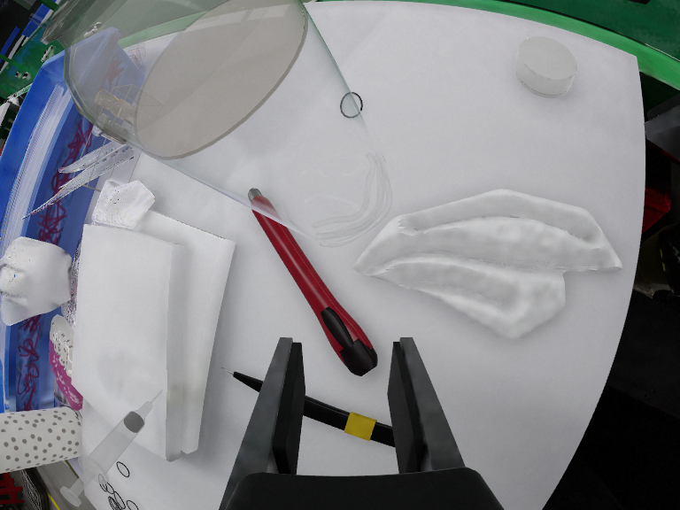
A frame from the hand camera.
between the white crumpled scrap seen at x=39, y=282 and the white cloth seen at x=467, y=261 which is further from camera white crumpled scrap
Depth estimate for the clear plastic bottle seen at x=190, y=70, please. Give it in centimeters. 4.9
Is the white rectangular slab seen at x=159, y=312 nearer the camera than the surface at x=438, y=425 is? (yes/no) no
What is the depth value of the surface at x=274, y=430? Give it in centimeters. 6.8
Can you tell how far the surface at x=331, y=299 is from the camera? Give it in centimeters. 17.0
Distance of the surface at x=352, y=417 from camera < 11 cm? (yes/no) no
